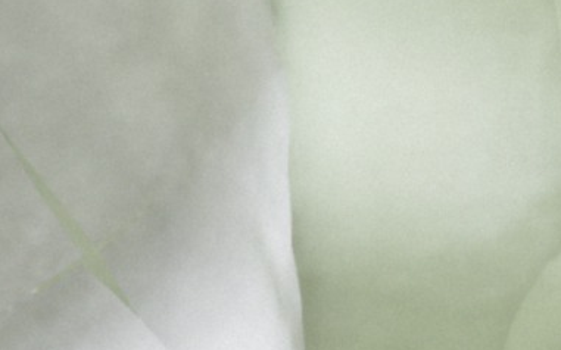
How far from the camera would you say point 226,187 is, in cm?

about 8.8 centimetres

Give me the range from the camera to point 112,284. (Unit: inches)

about 5.4 inches

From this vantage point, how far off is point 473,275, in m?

about 0.123 metres

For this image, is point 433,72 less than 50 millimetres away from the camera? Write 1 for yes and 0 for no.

0

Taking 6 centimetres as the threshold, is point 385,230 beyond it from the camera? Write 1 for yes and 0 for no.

1

